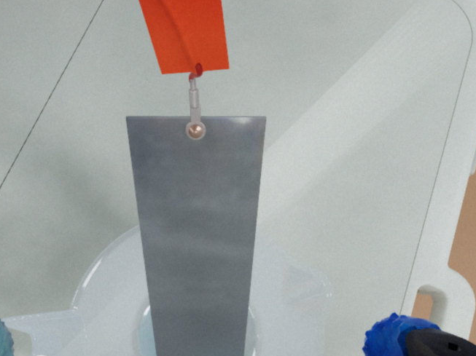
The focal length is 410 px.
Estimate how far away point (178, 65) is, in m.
0.109
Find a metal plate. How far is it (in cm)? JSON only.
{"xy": [203, 198], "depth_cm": 14.3}
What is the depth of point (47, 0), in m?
0.287
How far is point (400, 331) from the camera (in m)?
0.070
